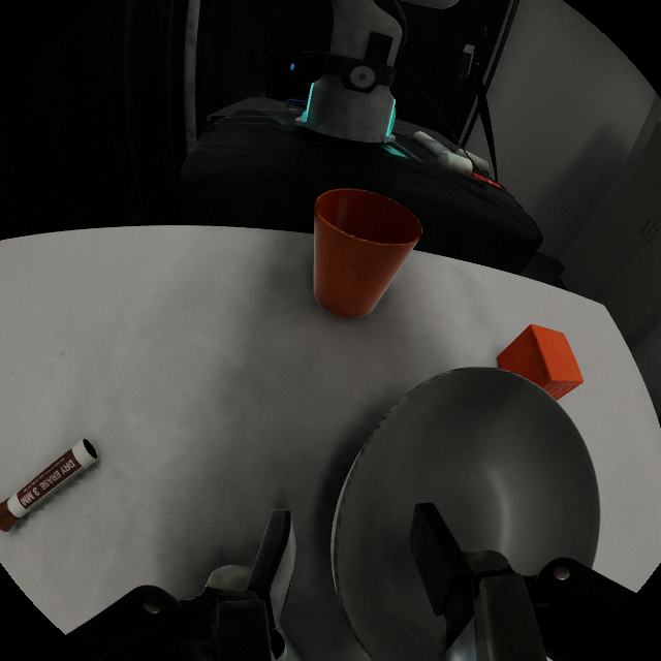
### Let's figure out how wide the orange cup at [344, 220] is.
2.7 in

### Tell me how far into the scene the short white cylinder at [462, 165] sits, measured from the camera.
15.4 in

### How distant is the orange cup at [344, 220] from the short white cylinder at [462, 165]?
13.5 in

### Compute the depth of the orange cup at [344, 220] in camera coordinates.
8.7 in

